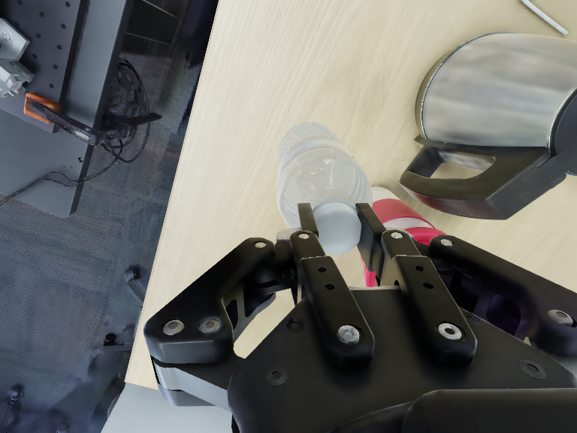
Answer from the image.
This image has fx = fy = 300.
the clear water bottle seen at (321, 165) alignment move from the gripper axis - Left: 0.004 meters, then up: 0.025 meters.
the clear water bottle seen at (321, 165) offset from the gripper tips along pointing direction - 0.020 meters.
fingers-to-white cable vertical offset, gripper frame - Up: 0.133 meters.
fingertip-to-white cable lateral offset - Right: 0.259 meters.
